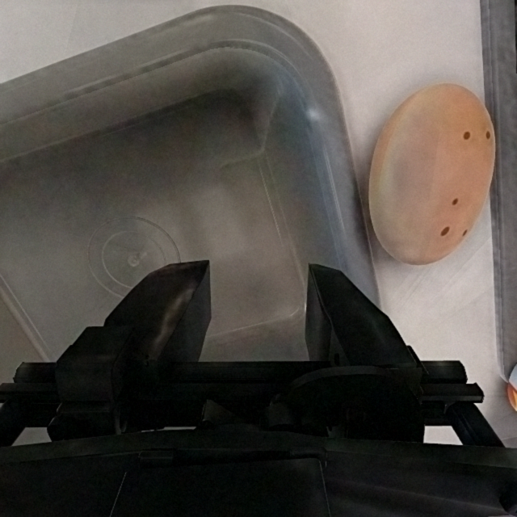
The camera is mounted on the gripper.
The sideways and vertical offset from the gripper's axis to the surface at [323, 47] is 0.9 in right and 2.9 in up.
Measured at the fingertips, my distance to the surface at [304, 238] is 3.1 in.
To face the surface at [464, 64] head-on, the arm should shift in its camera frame up.
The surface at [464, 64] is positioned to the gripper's right.
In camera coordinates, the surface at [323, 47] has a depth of 4.8 in.
